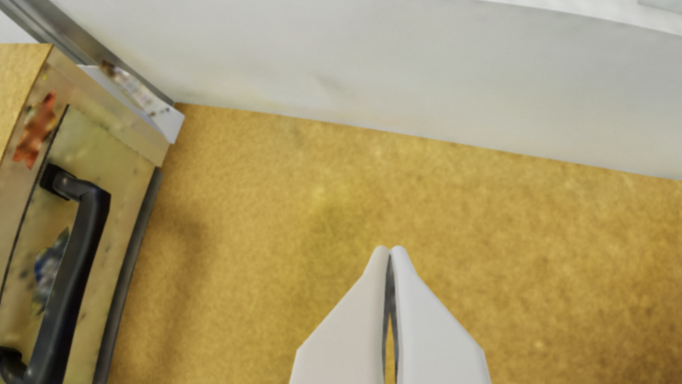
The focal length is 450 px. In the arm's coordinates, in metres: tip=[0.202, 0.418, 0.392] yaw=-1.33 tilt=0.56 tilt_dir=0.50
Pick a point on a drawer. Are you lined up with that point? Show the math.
Drawer: pixel (93, 201)
Spot straight below the gripper: (445, 315)
Error right in the picture ≈ -0.291 m
Error up in the picture ≈ 0.077 m
Picture right, in the arm's axes = (cos(yaw), sin(yaw)) = (cos(-1.33), sin(-1.33)) = (0.238, -0.971)
Picture up, in the arm's axes = (-sin(yaw), cos(yaw)) = (0.971, 0.238)
Move = error right × picture right + error up × picture up = -0.291 × (0.238, -0.971) + 0.077 × (0.971, 0.238) = (0.006, 0.301) m
Goal = tip + move = (0.202, 0.418) + (0.006, 0.301) = (0.208, 0.719) m
Length of the move = √(0.006² + 0.301²) = 0.301 m
Lined up (within 0.02 m)? 0.301 ≥ 0.02, so no
